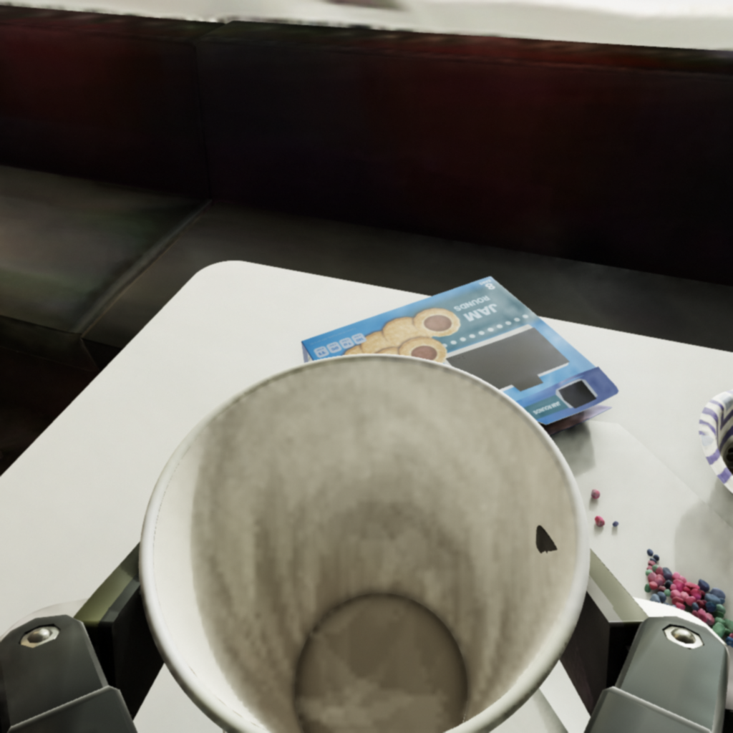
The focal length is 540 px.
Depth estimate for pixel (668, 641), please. 7.8 centimeters
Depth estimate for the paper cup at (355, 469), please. 16.4 centimeters
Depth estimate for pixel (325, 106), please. 105.3 centimeters
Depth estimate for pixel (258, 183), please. 118.4 centimeters
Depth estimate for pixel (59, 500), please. 39.8 centimeters
